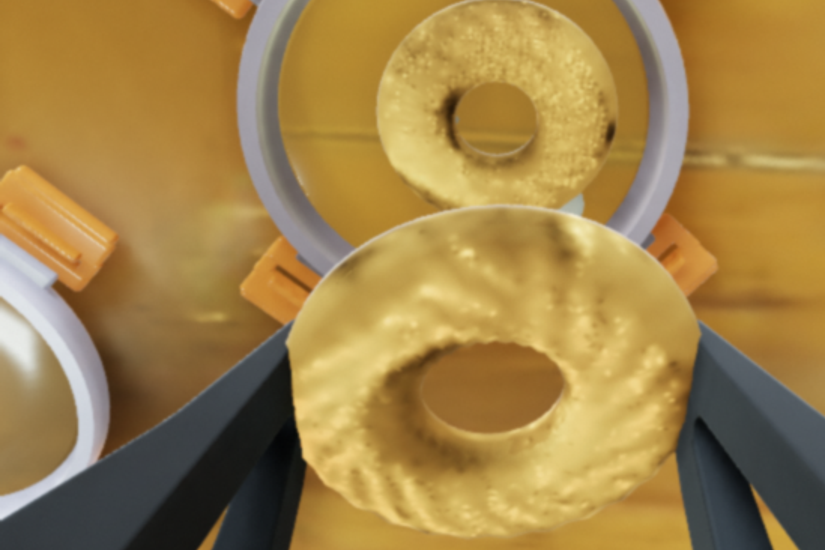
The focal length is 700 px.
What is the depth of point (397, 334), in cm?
9.4
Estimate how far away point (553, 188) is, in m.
0.190
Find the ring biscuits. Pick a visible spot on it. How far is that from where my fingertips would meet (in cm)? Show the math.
Where the fingertips would meet: at (492, 349), depth ≈ 11.3 cm
Ring biscuits: at (624, 424), depth ≈ 10.3 cm
Ahead = object depth - fingertip depth = 10.3 - 11.3 = -1.0 cm
Right of the fingertips ≈ 1.9 cm
Down from the fingertips ≈ 0.9 cm
Distance = √(ahead² + right² + down²) = √((-1.0)² + 1.9² + 0.9²) = 2.3 cm
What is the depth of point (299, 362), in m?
0.097
